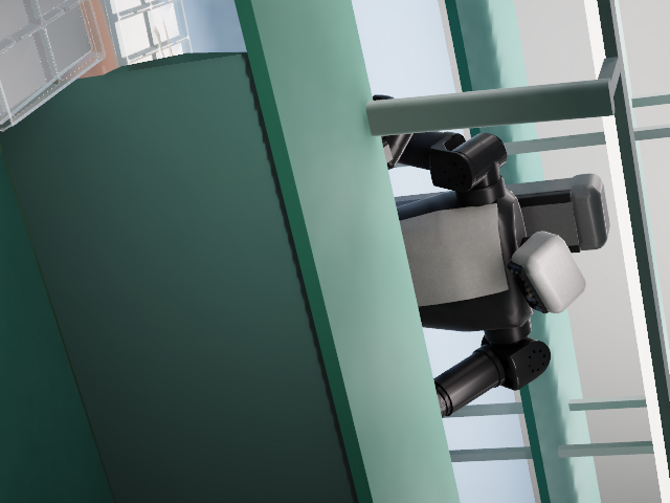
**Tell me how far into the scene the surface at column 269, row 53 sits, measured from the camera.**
approx. 2.15 m

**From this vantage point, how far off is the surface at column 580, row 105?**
approx. 2.47 m

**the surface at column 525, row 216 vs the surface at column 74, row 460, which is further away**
the surface at column 525, row 216

